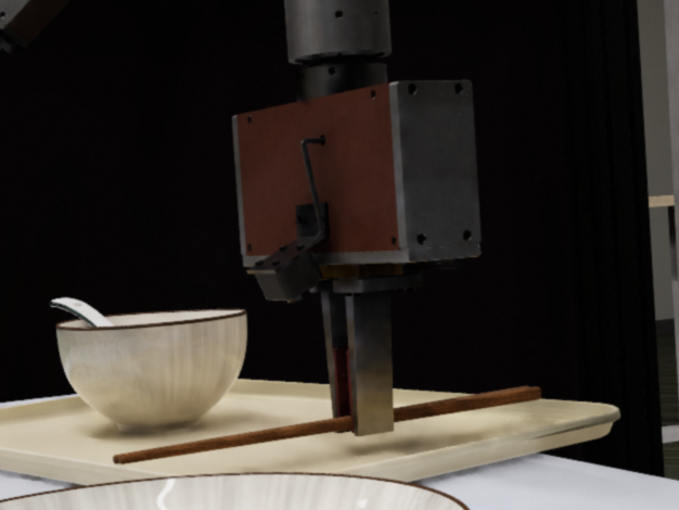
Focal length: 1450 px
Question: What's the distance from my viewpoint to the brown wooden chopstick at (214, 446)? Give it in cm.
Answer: 68.8 centimeters

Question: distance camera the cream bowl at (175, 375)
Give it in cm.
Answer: 82.6 centimeters

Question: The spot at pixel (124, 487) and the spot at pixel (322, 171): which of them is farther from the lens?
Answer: the spot at pixel (322, 171)

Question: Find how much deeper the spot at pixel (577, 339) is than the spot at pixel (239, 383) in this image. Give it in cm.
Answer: 108.3 centimeters

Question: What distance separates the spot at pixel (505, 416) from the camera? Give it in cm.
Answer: 82.7 centimeters

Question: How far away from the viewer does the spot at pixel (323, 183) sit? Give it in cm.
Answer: 71.9 centimeters

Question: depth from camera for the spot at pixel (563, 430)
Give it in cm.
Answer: 72.1 centimeters

